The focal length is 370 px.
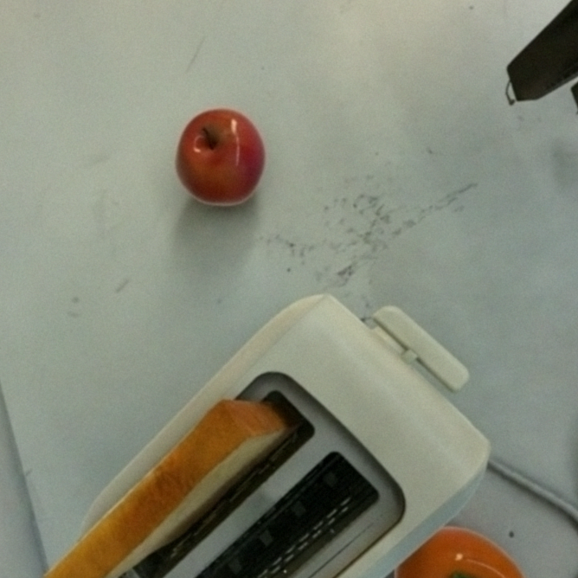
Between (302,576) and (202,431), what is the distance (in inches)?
4.01

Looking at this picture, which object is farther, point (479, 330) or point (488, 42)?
point (488, 42)

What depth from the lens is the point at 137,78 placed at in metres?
0.406

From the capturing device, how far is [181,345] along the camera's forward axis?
1.179 feet

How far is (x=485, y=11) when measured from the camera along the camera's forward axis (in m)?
0.371

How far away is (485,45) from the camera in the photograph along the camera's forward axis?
367 mm

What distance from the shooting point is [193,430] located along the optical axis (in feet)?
0.451

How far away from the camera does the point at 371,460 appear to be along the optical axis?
17.6 cm

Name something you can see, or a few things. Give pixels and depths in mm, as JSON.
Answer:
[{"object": "toast", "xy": [189, 466], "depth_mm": 134}, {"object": "red apple", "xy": [226, 138], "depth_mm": 305}]

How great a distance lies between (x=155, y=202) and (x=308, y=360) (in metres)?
0.283

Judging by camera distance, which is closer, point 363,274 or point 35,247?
point 363,274

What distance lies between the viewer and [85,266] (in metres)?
0.384

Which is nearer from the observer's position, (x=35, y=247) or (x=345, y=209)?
(x=345, y=209)

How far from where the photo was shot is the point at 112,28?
419 millimetres

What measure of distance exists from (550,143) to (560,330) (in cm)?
15.1

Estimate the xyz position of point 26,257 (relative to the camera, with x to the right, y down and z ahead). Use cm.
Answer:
(-30.9, -3.5, 39.5)

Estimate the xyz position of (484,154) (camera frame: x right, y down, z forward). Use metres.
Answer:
(0.158, -0.108, 0.354)

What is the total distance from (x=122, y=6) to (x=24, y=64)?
0.138 meters
